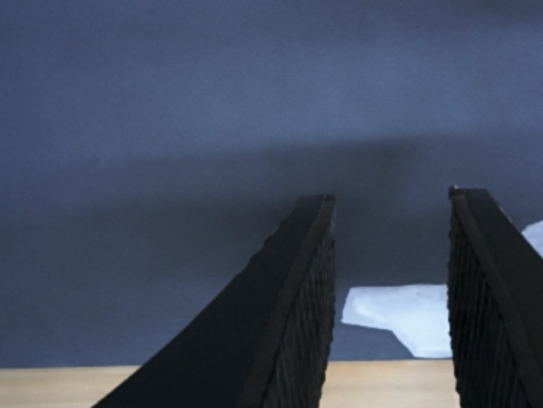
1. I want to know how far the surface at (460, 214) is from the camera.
0.071 m
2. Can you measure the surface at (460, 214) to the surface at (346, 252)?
0.070 m
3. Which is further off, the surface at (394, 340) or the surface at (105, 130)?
the surface at (394, 340)
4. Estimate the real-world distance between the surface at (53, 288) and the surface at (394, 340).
0.103 m
